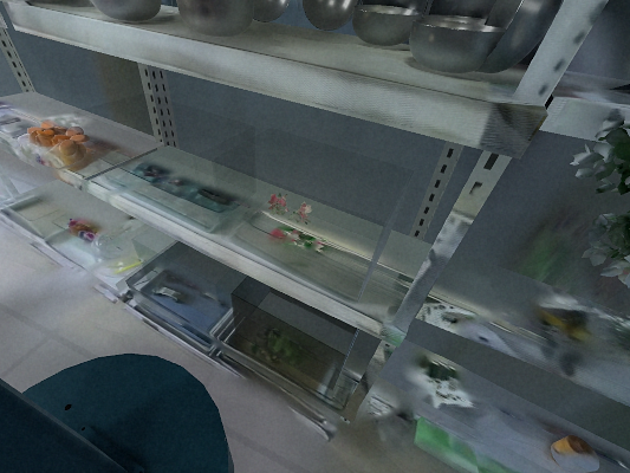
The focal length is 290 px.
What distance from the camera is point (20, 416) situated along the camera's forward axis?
0.926 feet

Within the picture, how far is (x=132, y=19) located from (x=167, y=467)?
0.834 meters

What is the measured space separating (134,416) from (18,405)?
410 millimetres

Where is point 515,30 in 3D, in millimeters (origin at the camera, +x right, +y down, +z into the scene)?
(212, -221, 329)

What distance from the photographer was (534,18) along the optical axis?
32.2cm

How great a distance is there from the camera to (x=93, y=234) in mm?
1192

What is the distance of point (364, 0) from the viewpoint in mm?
542

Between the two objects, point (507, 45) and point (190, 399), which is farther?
point (190, 399)

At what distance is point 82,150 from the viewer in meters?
0.850

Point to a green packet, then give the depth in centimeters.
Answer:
(465, 458), 86.5 centimeters

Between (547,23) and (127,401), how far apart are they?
0.958 m

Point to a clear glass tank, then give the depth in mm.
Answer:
[162, 157], 619 mm

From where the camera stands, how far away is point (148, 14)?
18.63 inches

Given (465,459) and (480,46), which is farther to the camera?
(465,459)

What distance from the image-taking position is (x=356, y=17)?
494 mm

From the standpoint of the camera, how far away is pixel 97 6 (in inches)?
17.54

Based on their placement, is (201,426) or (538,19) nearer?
(538,19)

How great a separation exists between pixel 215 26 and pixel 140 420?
2.535ft

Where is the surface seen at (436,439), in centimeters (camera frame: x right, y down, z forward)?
(35.2, 60.3, 89.0)
